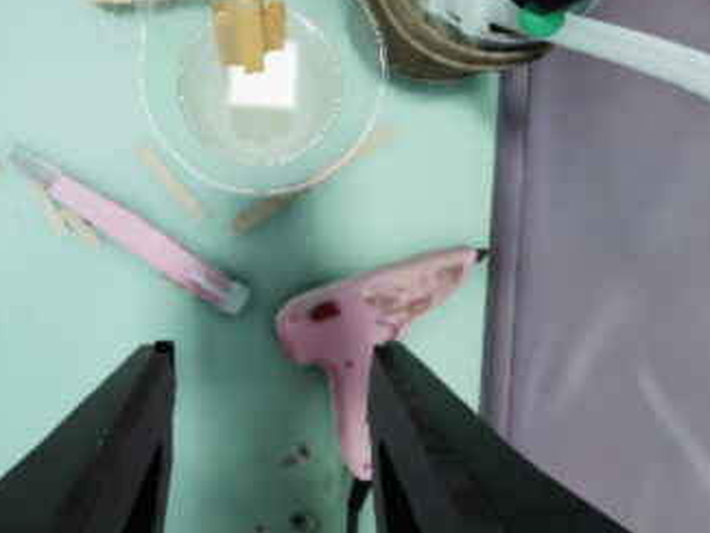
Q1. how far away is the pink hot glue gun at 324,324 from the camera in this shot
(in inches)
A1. 13.2 inches.

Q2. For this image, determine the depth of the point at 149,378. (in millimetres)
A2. 81 millimetres.

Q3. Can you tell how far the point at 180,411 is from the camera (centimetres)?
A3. 36.3 centimetres.

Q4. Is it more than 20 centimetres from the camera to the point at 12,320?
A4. Yes.

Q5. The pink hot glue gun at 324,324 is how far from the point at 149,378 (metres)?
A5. 0.256 metres.

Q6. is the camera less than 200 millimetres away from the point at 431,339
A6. No.

